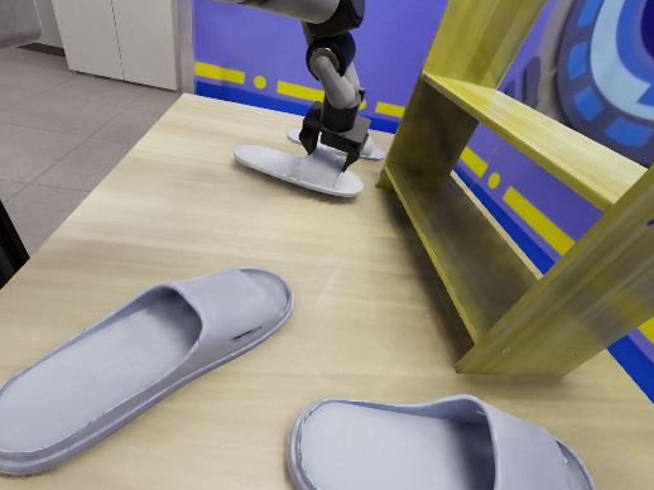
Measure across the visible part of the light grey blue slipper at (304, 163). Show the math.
Physical size ≈ 24.3 cm
Endpoints: (248, 145), (363, 183)
Apparent size = √((363 - 248)² + (183 - 145)²) = 121 px
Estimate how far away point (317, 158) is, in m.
0.561
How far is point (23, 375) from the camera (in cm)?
24.5
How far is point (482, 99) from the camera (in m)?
0.447
